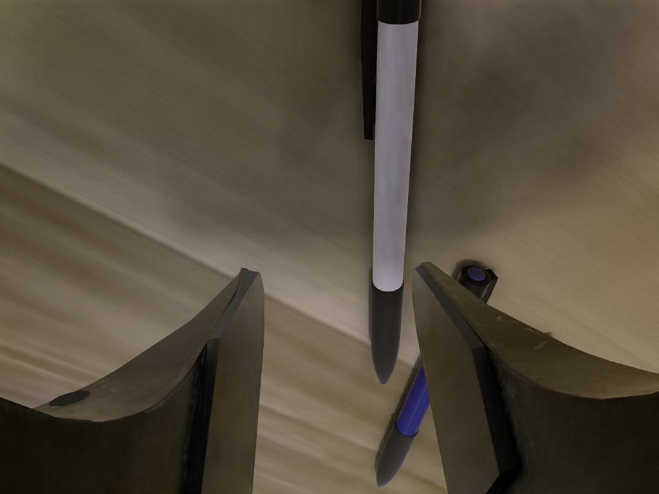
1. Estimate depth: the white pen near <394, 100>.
Depth: 0.133 m.
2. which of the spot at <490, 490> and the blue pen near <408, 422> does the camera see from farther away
It would be the blue pen near <408, 422>.
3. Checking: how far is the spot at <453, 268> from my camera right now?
Roughly 0.182 m.
